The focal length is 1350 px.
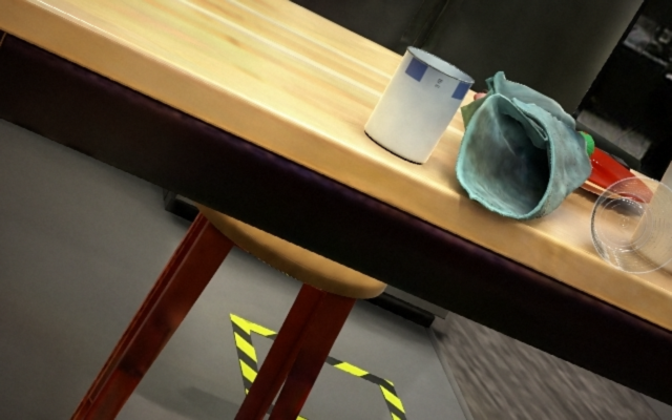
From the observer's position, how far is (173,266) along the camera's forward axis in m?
2.209

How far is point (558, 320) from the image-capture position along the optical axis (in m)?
1.383

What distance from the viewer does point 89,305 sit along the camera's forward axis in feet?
9.993

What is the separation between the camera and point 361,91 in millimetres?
1492

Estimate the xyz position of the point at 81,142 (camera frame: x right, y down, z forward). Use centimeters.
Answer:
(-23.1, -6.1, 122.8)

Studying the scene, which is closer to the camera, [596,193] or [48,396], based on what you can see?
[596,193]

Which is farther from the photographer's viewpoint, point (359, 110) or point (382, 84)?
point (382, 84)

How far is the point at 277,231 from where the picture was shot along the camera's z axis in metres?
1.294

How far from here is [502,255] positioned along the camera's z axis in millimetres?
1352

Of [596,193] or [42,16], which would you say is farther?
[596,193]

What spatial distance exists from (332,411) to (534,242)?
1.957 metres

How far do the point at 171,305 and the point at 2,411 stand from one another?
0.657 meters

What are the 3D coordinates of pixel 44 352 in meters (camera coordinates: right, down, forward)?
(-0.590, 0.288, 2.741)

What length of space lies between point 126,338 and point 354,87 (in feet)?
3.003

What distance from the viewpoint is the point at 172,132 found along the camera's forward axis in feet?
4.063

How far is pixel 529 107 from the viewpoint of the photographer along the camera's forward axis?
4.618ft

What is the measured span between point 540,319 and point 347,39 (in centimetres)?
53.0
